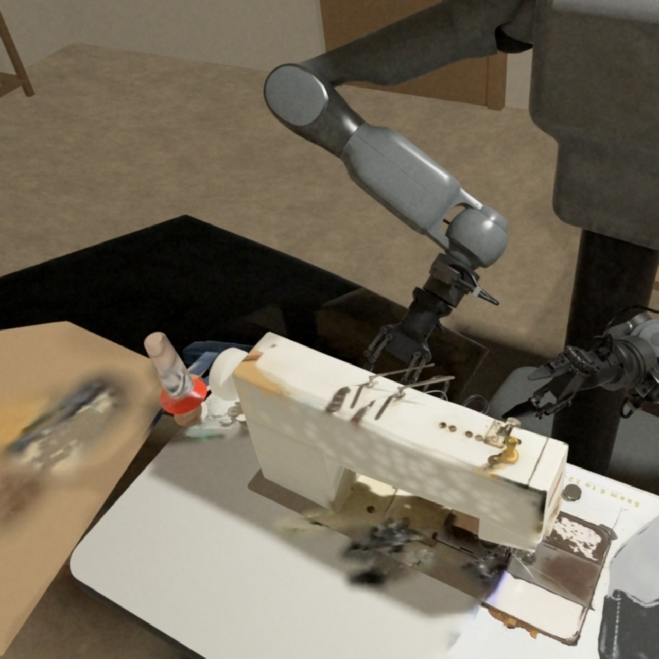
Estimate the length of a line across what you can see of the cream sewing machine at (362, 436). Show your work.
Actual size ≈ 57.0 cm
Opposite edges: (232, 374), (604, 552)
Apparent size = √((604 - 232)² + (552 - 374)²) = 412 px
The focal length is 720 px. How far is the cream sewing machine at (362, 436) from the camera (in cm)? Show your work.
Distance from the camera = focal length × actual size / apparent size = 720 × 57.0 / 412 = 99.6 cm
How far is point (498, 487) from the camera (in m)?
0.82
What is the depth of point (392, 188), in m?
1.09
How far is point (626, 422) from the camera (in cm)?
176.1
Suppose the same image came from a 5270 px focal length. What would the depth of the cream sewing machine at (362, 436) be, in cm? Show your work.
Distance from the camera = focal length × actual size / apparent size = 5270 × 57.0 / 412 = 729.1 cm
